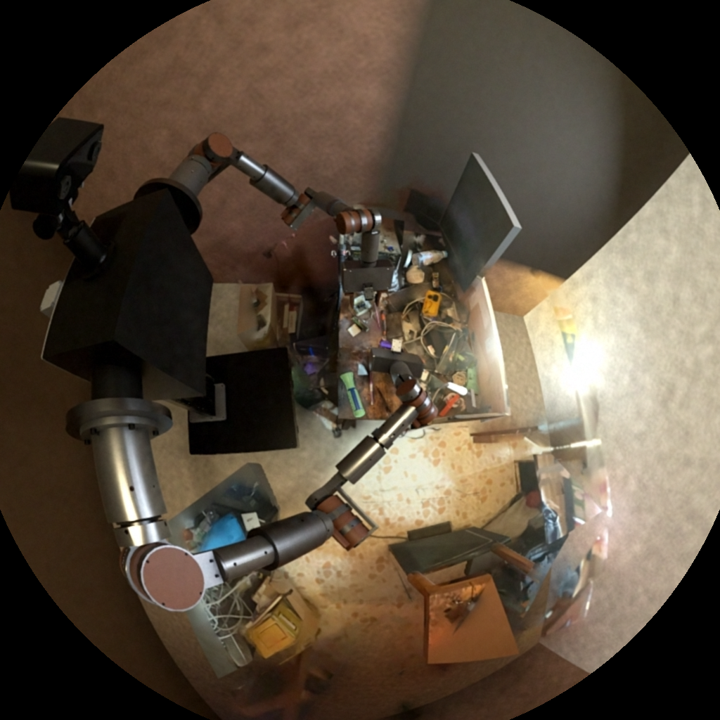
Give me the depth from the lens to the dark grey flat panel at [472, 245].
approximately 35.1 inches
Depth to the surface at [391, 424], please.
approximately 21.9 inches
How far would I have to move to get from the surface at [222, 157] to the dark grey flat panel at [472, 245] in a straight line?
approximately 34.4 inches
